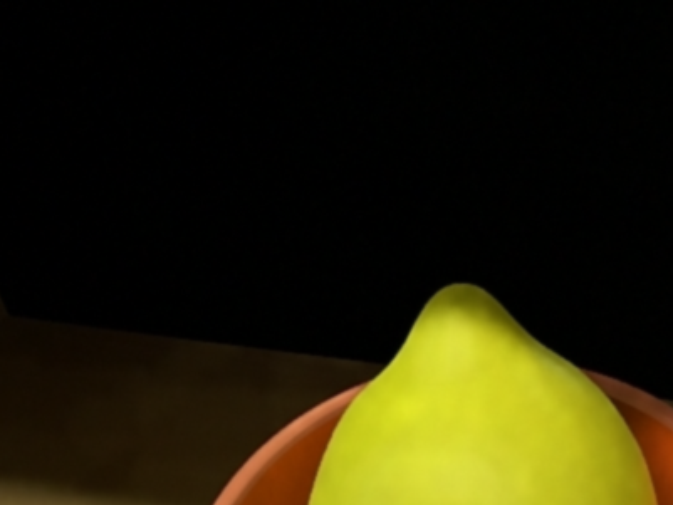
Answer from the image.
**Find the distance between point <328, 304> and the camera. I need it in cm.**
23.1cm

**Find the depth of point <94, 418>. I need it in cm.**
23.4cm

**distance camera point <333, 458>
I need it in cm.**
8.9cm

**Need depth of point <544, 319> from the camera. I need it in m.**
0.208m

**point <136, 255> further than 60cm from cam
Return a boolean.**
False

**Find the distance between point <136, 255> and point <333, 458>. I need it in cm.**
16.5cm

